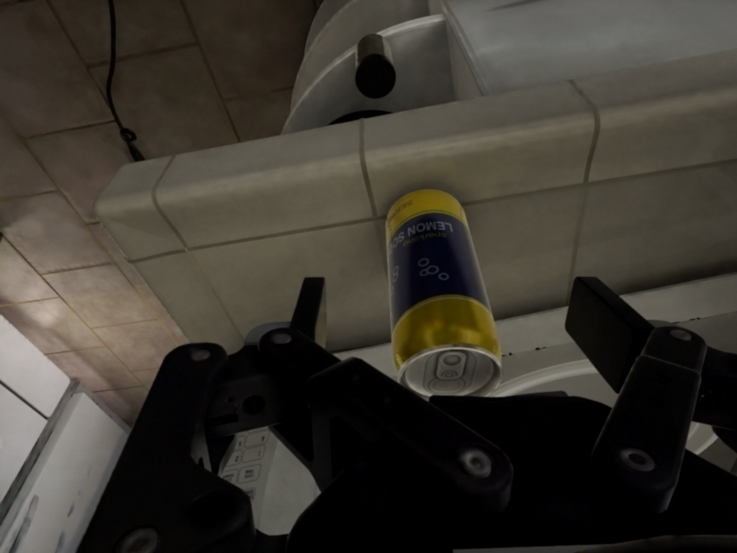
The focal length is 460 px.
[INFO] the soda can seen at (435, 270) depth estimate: 26.2 centimetres
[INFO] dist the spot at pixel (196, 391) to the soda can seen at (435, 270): 18.6 centimetres
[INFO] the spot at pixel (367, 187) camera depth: 32.9 centimetres
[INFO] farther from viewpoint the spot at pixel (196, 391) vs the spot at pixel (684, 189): the spot at pixel (684, 189)
